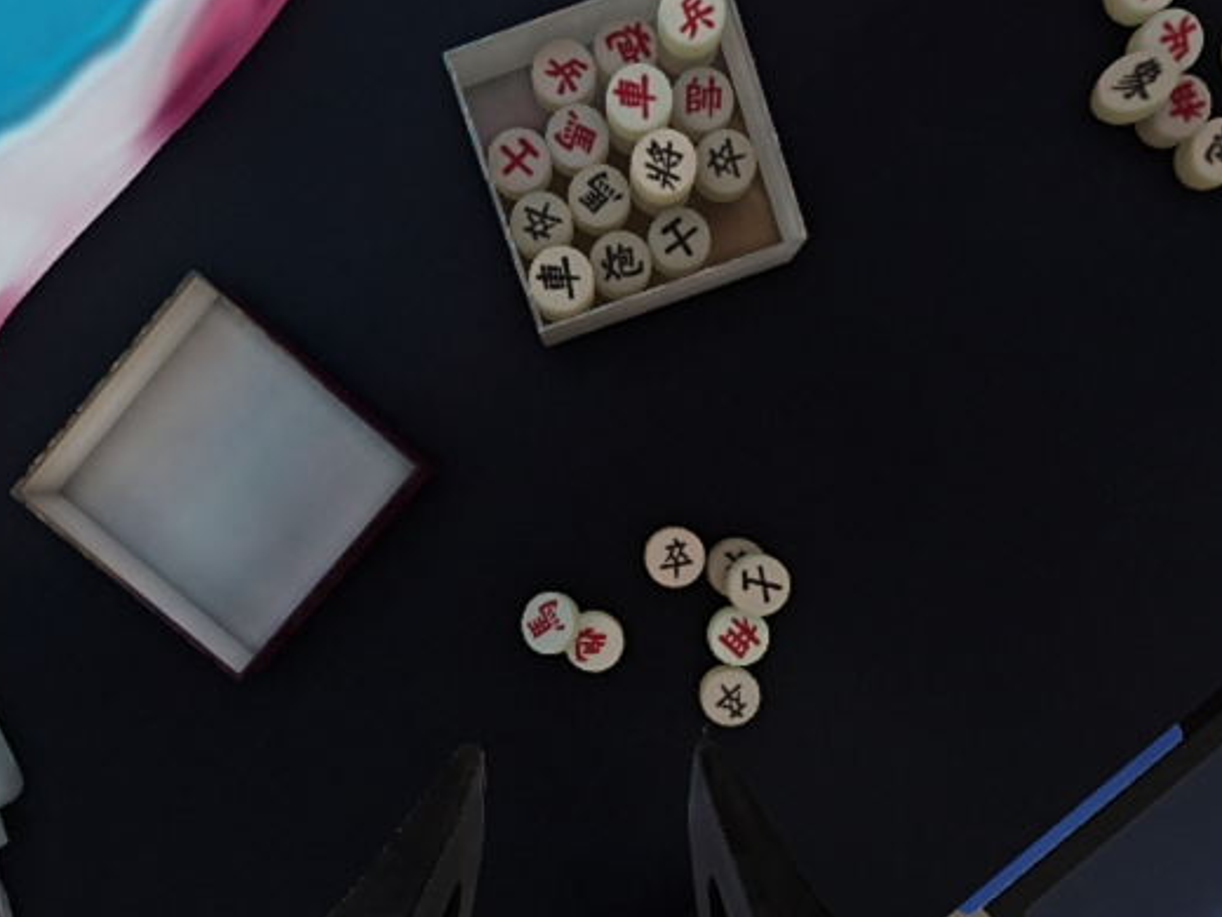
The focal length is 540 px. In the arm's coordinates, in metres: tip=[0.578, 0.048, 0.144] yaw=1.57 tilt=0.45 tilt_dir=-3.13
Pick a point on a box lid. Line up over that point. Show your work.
Box lid: at (238, 473)
Spot straight below the gripper: (599, 595)
Gap right in the picture ≈ -0.165 m
Gap up in the picture ≈ 0.050 m
Picture right, in the arm's axes = (cos(yaw), sin(yaw)) = (cos(1.57), sin(1.57)) = (0.001, 1.000)
Picture up, in the arm's axes = (-sin(yaw), cos(yaw)) = (-1.000, 0.001)
Move = gap right × picture right + gap up × picture up = -0.165 × (0.001, 1.000) + 0.050 × (-1.000, 0.001) = (-0.050, -0.165) m
Target = tip + move = (0.578, 0.048) + (-0.050, -0.165) = (0.528, -0.117) m
Distance to move = √((-0.050)² + (-0.165)²) = 0.172 m
Lined up before the move (within 0.02 m)? 0.172 ≥ 0.02, so no
